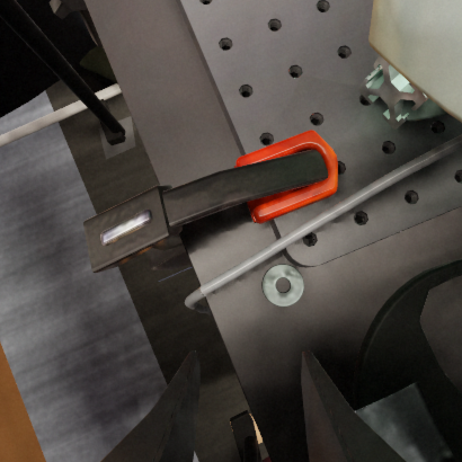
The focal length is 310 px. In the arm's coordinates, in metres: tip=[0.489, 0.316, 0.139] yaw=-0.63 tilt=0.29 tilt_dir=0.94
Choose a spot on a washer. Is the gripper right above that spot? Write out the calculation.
Washer: pixel (276, 274)
Where the gripper would land: (249, 338)
Error right in the image ~ 0.013 m
Error up in the image ~ 0.030 m
Image right, in the arm's axes = (cos(yaw), sin(yaw)) = (cos(-0.63), sin(-0.63)) = (0.808, -0.589)
Image up, in the arm's axes = (-sin(yaw), cos(yaw)) = (0.589, 0.808)
Move = error right * image right + error up * image up = 0.013 * (0.808, -0.589) + 0.030 * (0.589, 0.808) = (0.028, 0.017) m
New position = tip + move = (0.489, 0.316) + (0.028, 0.017) = (0.517, 0.333) m
Length of the move = sqrt(0.028**2 + 0.017**2) = 0.033 m
Lined up (within 0.02 m)? 0.033 >= 0.02, so no
